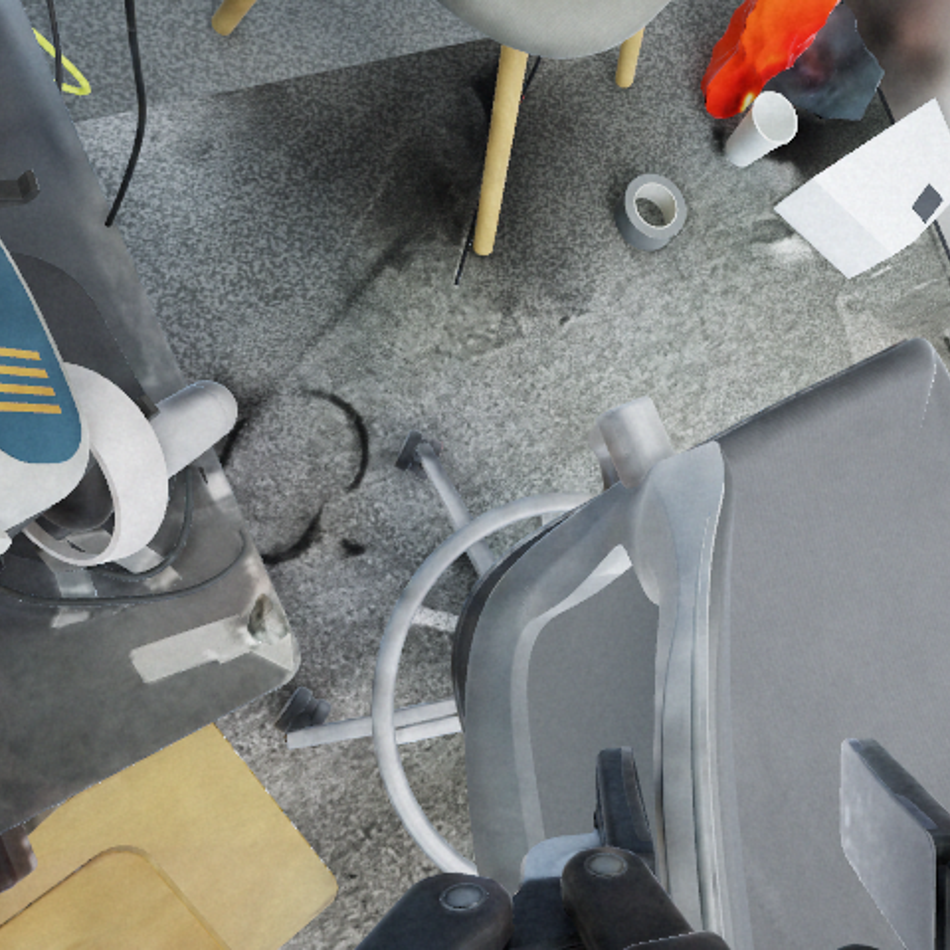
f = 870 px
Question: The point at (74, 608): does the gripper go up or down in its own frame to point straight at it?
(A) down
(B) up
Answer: (A) down

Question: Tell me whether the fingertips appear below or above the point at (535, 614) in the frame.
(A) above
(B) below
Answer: (B) below

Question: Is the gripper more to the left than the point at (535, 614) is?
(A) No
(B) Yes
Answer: (A) No

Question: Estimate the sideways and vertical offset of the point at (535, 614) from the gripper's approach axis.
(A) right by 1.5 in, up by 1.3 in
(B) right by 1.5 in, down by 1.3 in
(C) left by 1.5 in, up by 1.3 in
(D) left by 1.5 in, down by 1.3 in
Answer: (D) left by 1.5 in, down by 1.3 in

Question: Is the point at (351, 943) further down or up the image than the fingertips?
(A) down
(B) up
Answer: (A) down

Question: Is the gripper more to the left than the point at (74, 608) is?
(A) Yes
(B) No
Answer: (B) No

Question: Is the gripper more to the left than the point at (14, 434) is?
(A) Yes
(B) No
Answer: (B) No

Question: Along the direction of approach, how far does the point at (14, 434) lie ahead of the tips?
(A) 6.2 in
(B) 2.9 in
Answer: (A) 6.2 in

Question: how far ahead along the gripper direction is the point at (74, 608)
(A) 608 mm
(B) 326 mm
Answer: (B) 326 mm

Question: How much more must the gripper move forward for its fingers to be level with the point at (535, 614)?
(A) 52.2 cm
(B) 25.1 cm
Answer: (B) 25.1 cm

